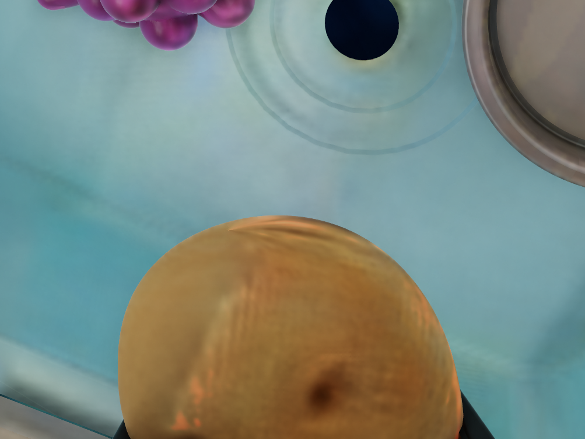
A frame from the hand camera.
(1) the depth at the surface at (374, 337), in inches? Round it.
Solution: ~5in
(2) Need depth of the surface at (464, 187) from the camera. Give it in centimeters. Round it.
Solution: ~22cm
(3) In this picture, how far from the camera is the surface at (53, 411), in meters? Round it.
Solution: ~0.20m
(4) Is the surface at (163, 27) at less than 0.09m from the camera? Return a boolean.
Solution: false
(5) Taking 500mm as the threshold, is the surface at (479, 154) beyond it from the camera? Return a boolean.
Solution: false
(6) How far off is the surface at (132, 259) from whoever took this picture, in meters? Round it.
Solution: ~0.23m
